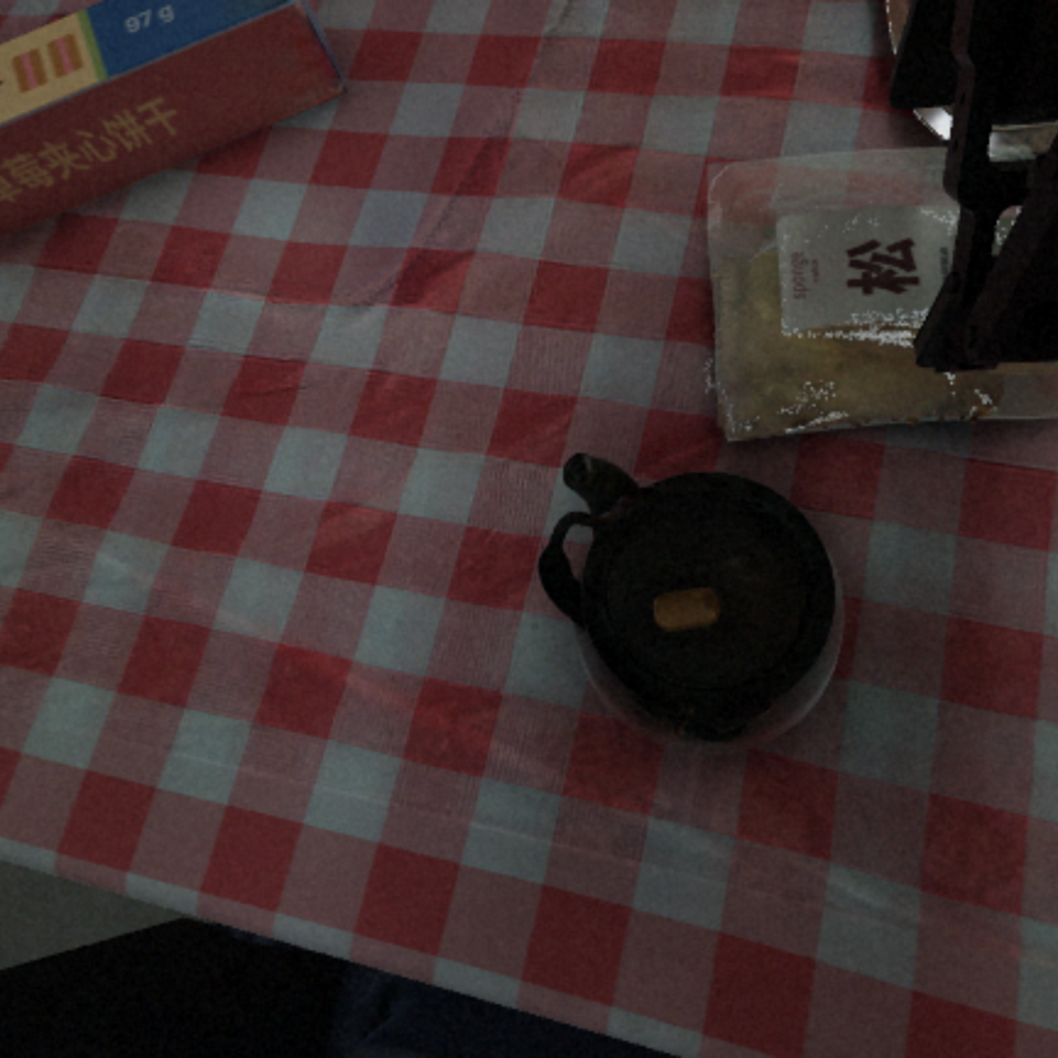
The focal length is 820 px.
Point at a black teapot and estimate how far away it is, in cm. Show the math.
Pixel: (731, 718)
Edge pixels: (544, 590), (842, 631)
Apparent size = sqrt((842 - 544)^2 + (631 - 590)^2) = 301 px
Real size ≈ 9.1 cm
Distance = focal length * real size / apparent size = 820 * 9.1 / 301 = 24.8 cm
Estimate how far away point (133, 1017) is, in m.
0.443
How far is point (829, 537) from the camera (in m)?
0.303
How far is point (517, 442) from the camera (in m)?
0.331
